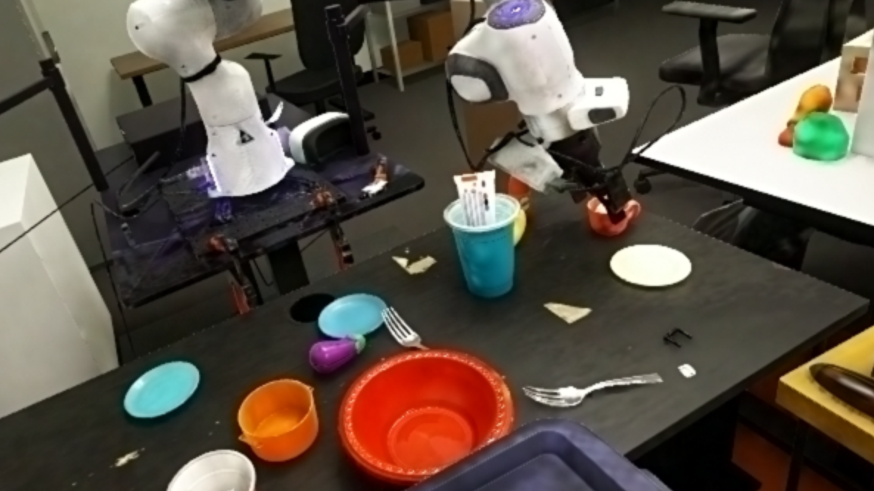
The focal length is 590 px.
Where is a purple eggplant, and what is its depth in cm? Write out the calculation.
Location: (351, 344)
Opposite edges: (310, 361), (363, 347)
Size in the image = √((363 − 310)² + (361 − 347)²) = 55 px
True size ≈ 7.1 cm
Distance from the camera = focal length × true size ÷ size in the image = 590 × 7.1 ÷ 55 = 76.2 cm
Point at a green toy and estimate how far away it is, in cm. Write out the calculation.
Location: (818, 133)
Opposite edges: (821, 112), (821, 160)
Size in the image = 160 − 112 = 48 px
True size ≈ 9.1 cm
Distance from the camera = focal length × true size ÷ size in the image = 590 × 9.1 ÷ 48 = 111.9 cm
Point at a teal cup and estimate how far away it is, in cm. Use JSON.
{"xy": [493, 270], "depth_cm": 79.3}
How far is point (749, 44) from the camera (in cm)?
219.3
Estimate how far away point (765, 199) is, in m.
1.080
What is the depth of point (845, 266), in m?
1.813
